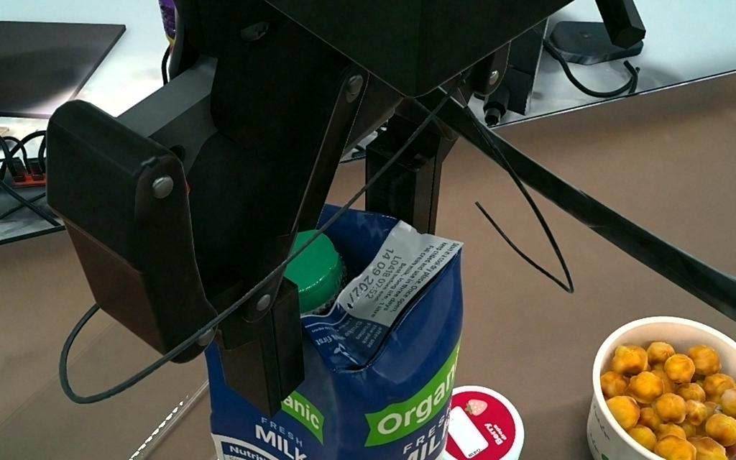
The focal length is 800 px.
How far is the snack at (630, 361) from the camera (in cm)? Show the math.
Physical span ≈ 2.3 cm
Edges: (611, 361), (647, 361)
Span in pixels = 647 - 611 = 36 px
Depth = focal length * physical span / span in pixels = 800 * 2.3 / 36 = 51.1 cm
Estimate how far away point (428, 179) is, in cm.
25.1
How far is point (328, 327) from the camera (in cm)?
23.6
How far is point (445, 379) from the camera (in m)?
0.253
